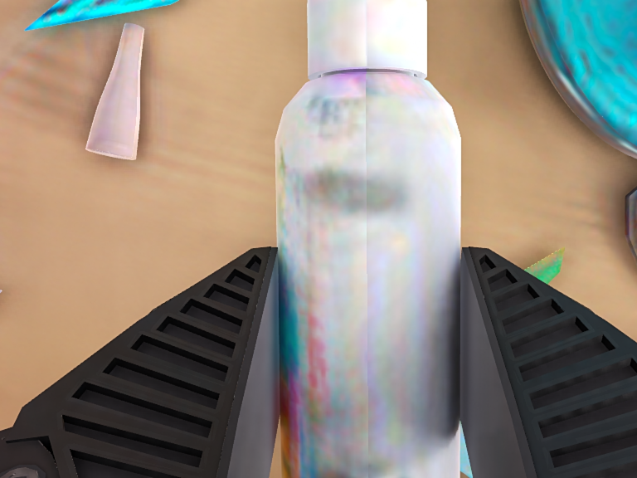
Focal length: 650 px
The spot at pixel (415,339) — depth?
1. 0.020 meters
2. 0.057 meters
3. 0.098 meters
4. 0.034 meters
3. 0.098 meters
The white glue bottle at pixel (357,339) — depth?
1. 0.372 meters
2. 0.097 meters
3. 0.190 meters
2. 0.097 meters
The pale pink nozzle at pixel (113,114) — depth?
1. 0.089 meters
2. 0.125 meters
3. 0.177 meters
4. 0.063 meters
3. 0.177 meters
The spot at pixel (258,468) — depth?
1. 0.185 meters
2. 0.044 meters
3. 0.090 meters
3. 0.090 meters
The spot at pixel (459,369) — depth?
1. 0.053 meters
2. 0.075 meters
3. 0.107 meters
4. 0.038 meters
3. 0.107 meters
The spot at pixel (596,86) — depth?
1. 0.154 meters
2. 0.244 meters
1. 0.154 meters
